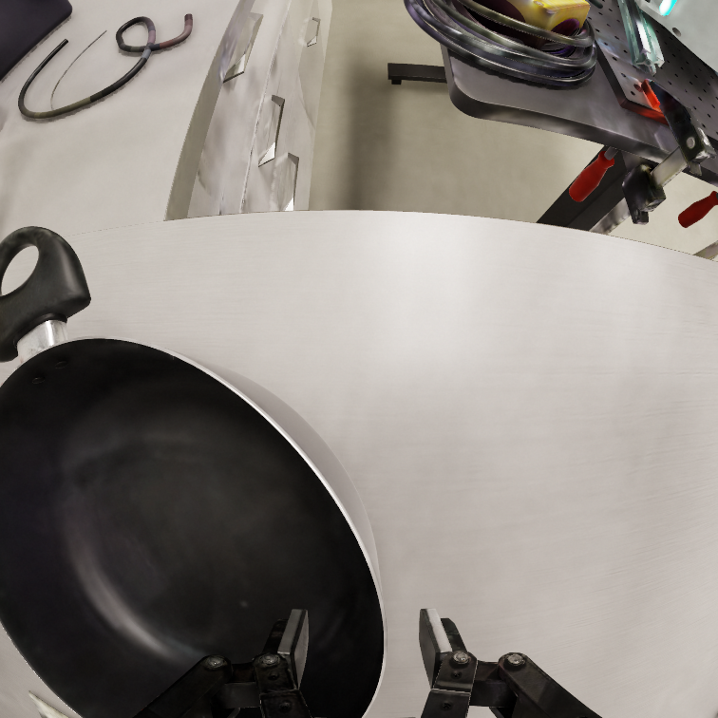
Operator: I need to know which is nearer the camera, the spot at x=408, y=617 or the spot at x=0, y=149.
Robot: The spot at x=408, y=617
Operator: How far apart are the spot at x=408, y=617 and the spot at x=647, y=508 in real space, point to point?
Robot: 20.4 cm
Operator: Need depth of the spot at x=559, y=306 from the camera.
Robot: 23.8 cm
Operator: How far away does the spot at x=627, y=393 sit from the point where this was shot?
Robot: 23.0 cm
